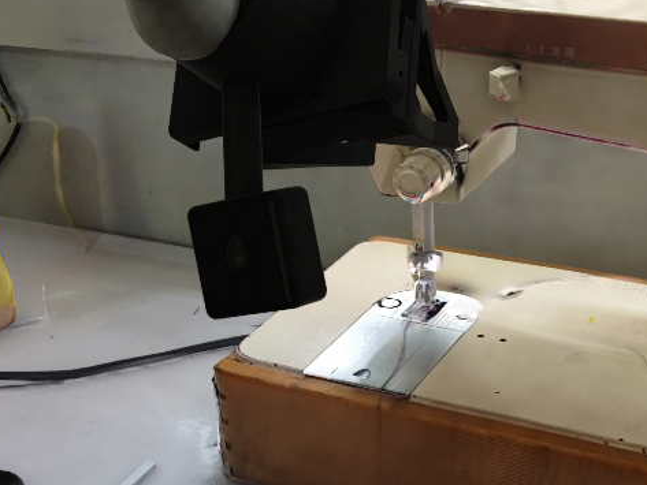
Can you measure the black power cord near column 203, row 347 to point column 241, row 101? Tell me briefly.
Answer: Approximately 0.449 meters.
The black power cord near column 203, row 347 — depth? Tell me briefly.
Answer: It's about 0.890 meters away.
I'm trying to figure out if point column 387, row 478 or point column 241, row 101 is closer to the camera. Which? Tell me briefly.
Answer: The nearer one is point column 241, row 101.
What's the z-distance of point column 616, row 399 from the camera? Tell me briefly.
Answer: Roughly 0.661 meters.
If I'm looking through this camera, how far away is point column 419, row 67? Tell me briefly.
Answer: About 0.531 meters.
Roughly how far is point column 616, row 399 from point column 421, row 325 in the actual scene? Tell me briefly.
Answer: Just about 0.131 meters.
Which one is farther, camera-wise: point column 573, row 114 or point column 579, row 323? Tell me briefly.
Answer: Point column 579, row 323 is the farther one.
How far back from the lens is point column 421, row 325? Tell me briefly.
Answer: Close to 0.747 meters.
